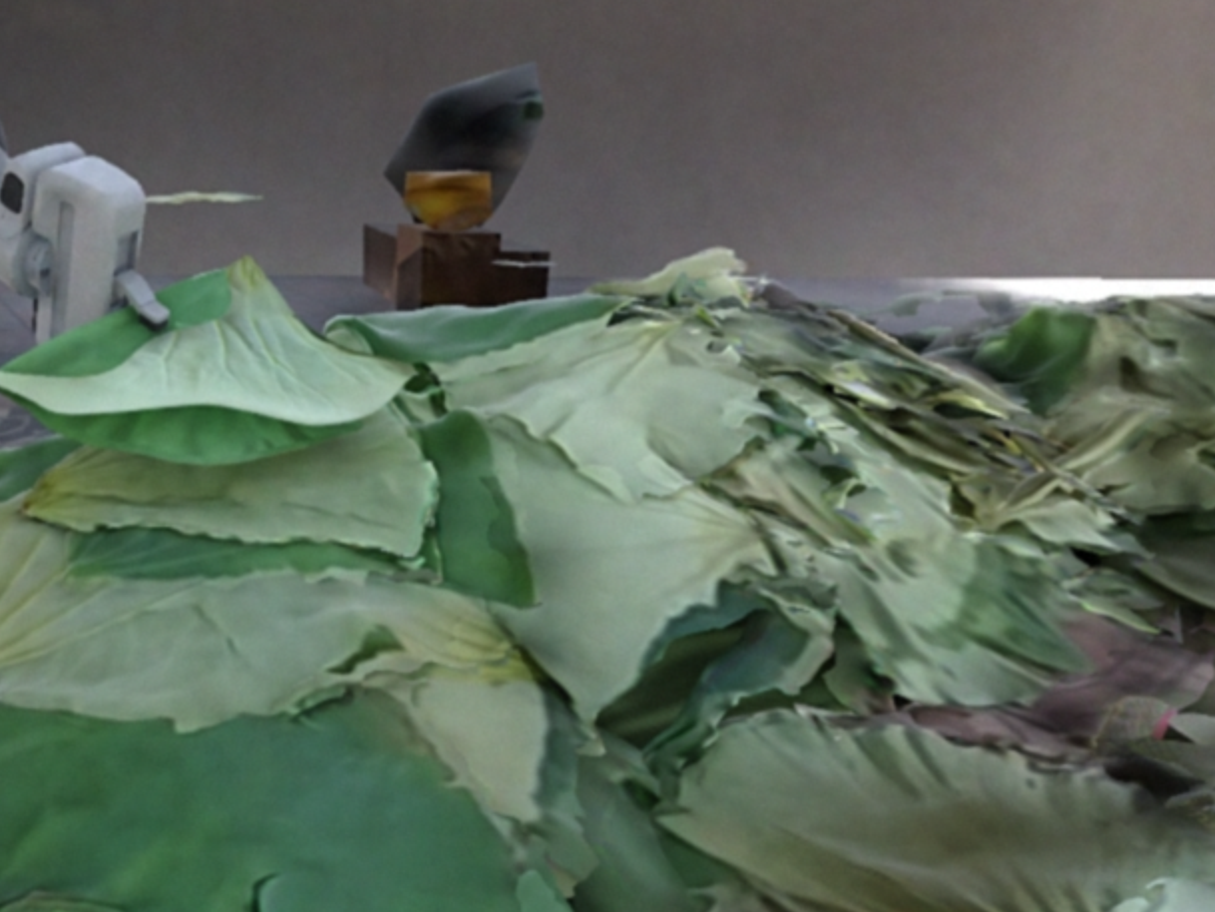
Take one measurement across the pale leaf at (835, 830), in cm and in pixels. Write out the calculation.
Physical span ~ 41.5 cm
Opposite edges: (648, 814), (1178, 860)
Span in pixels = sqrt((1178 - 648)**2 + (860 - 814)**2) = 532 px
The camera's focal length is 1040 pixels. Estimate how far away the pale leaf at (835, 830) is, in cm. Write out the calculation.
Depth = focal length * physical span / span in pixels = 1040 * 41.5 / 532 = 81.1 cm
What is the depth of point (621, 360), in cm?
103.0
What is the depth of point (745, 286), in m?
1.395
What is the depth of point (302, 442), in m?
0.792
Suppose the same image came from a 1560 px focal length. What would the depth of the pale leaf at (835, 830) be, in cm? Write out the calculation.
Depth = focal length * physical span / span in pixels = 1560 * 41.5 / 532 = 121.7 cm
